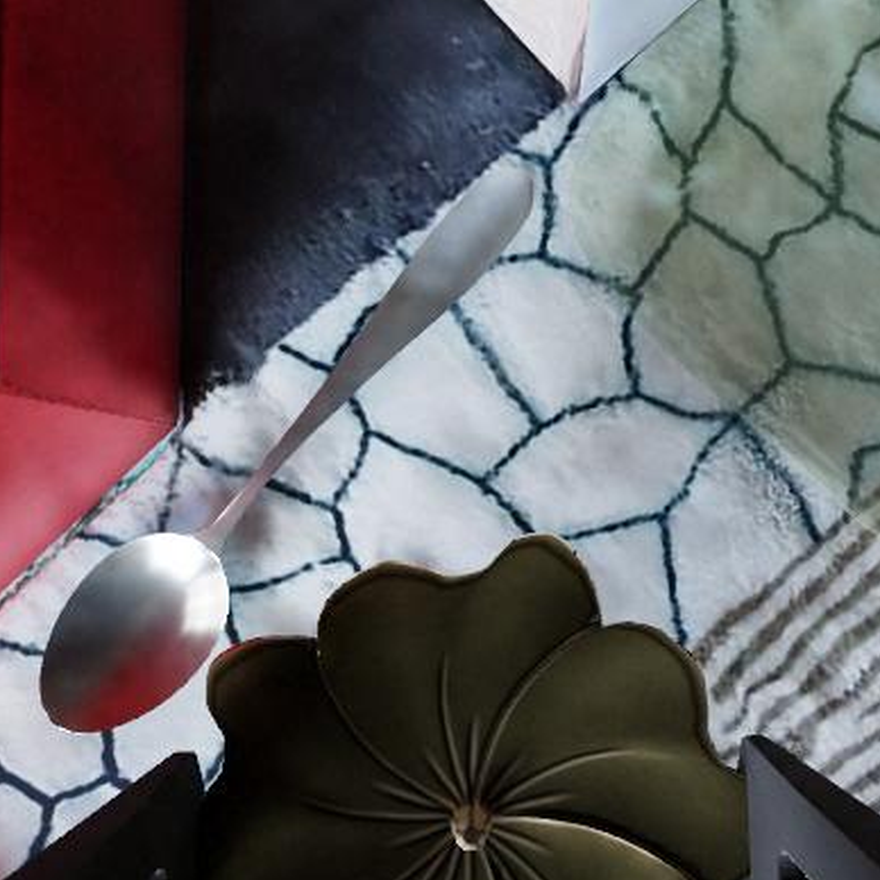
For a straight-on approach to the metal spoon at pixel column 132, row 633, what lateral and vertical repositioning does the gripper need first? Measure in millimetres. left: 62 mm, then up: 2 mm
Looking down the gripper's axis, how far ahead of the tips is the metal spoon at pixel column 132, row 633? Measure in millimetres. 32 mm
